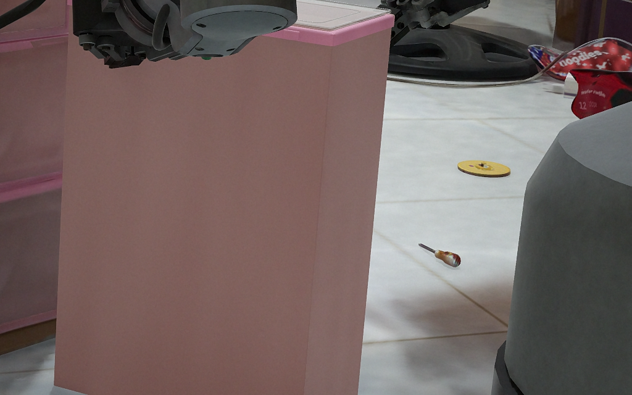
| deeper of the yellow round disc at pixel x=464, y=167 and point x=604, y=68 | point x=604, y=68 |
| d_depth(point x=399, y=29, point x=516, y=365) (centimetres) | 19 |
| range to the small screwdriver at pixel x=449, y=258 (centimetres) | 143 |
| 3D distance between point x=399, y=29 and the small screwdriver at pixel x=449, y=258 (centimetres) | 41 |
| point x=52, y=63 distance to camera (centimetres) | 113 |
